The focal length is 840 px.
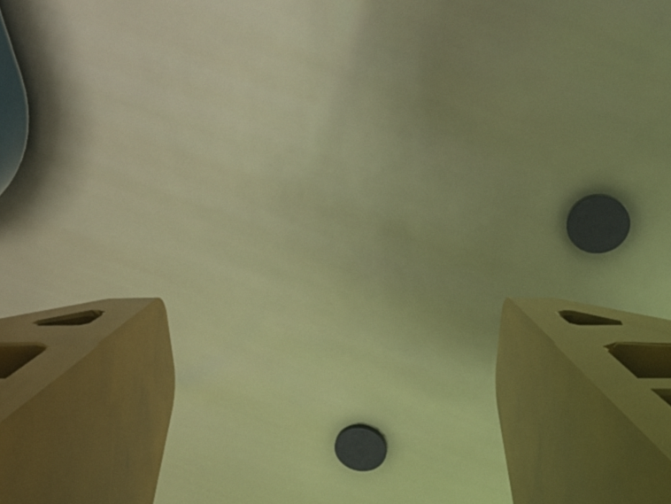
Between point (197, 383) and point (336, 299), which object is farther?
point (197, 383)

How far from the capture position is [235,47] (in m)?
0.258

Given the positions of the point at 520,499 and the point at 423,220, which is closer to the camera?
the point at 520,499

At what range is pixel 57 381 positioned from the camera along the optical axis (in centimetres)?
6.7

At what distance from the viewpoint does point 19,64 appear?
27.2 cm

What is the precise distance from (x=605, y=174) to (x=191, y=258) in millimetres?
139

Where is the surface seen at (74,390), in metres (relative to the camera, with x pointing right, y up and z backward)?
(-0.022, -0.011, -0.071)

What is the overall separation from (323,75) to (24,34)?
96 mm

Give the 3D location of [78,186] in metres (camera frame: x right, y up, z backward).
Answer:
(-0.087, 0.022, -0.287)

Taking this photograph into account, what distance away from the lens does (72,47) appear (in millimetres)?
267

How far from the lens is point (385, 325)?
289 mm

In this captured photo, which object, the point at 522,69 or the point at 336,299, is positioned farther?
the point at 336,299

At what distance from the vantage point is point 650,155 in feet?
0.822

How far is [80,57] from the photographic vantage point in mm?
268

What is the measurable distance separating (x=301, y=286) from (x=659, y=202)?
119mm

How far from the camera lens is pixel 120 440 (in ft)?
0.274

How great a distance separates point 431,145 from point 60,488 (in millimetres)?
206
